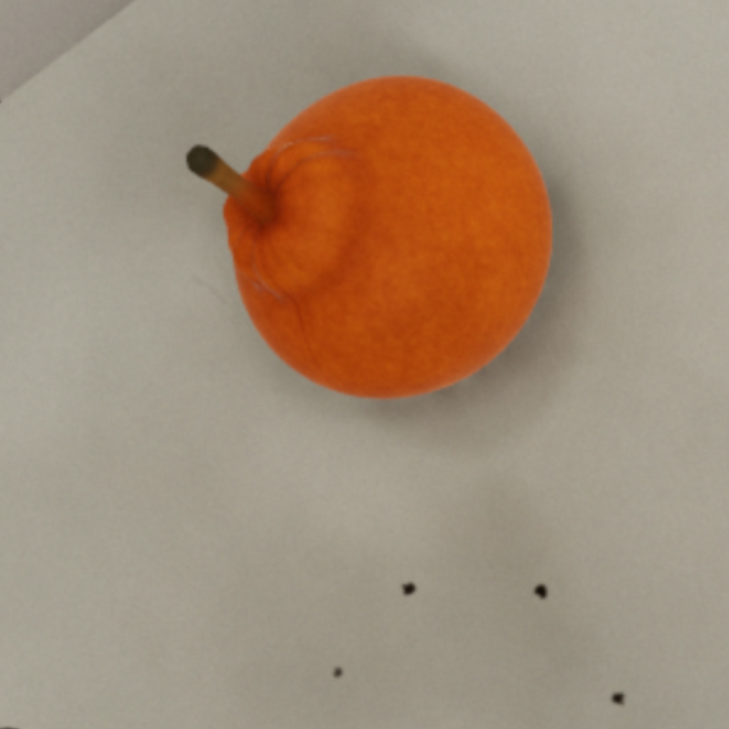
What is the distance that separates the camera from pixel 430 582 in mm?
275

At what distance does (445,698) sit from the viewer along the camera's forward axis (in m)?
0.269

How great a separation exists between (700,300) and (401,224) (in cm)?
9.0

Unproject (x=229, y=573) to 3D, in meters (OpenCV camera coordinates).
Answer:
(-0.039, 0.060, 0.298)

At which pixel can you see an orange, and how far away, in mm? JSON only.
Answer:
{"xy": [347, 254], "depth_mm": 217}

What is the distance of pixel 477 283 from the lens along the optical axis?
0.747 ft

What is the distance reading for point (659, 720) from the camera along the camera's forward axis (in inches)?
9.79

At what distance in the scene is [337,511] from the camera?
28.8cm

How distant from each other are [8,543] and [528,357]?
0.588 feet

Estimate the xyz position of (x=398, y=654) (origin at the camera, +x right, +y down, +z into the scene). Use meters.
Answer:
(0.009, 0.077, 0.275)

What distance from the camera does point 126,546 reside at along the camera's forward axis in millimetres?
312

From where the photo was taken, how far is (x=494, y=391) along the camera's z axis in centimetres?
27.6

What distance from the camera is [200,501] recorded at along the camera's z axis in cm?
30.5
